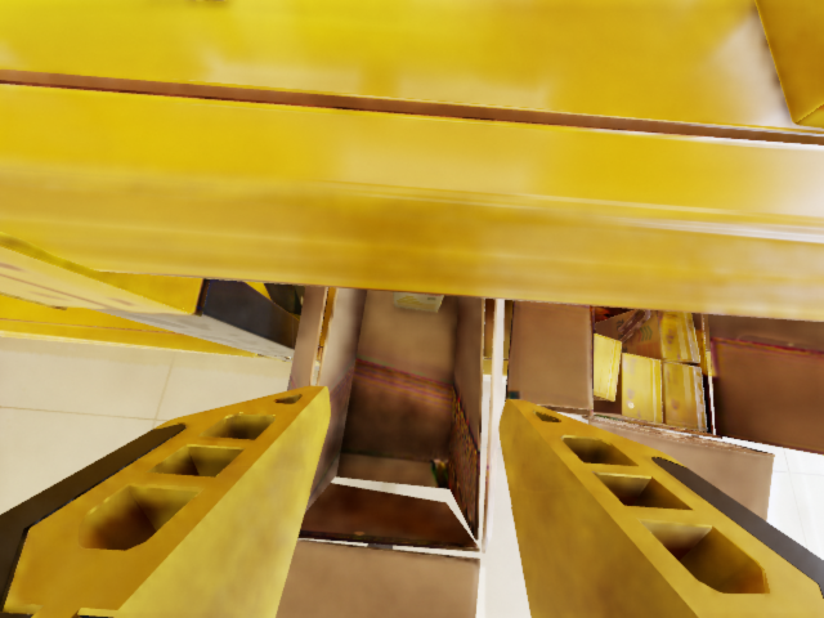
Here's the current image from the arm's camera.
gripper has to go right for the point at (192, 68)? nope
displacement to the point at (767, 18), fingertip origin, gripper axes
Answer in a sentence. The displacement from the fingertips to the point at (767, 18) in the end-effector frame is 0.080 m right, 0.097 m up and 0.027 m forward.
Tell me how the hand must move, in its own frame, to be at the point at (201, 8). Answer in a sentence. The TCP reaches the point at (201, 8) after a tool-frame translation of 0.049 m left, 0.098 m up and 0.021 m forward.
how far ahead along the gripper direction is the point at (192, 68)
Answer in a sentence. Projected onto the approach axis, the distance from the fingertips to the point at (192, 68) comes to 0.008 m.
